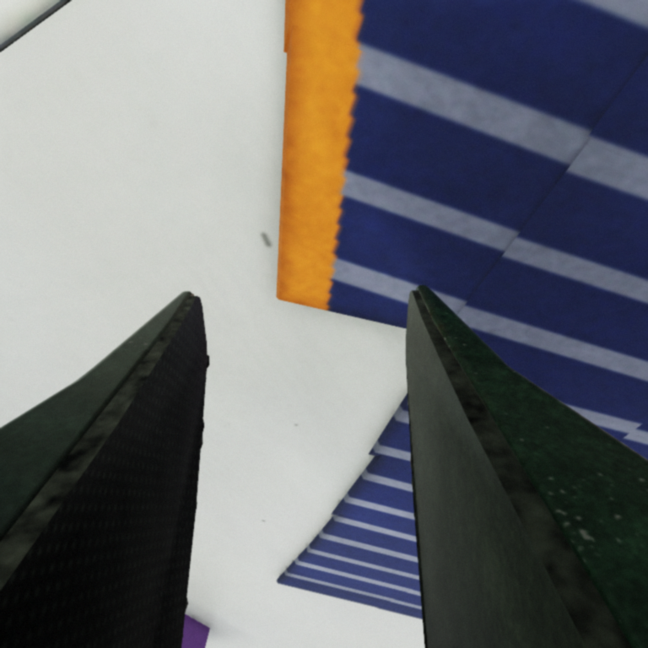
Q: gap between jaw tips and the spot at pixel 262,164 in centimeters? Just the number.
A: 6.1
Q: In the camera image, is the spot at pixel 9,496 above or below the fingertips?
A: below
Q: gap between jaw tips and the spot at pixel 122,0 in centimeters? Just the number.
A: 8.3
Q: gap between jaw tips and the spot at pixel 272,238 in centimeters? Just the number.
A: 6.3
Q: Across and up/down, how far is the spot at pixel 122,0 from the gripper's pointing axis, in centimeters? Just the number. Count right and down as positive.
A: -3.8, -5.9
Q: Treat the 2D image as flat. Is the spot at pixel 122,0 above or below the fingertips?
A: above
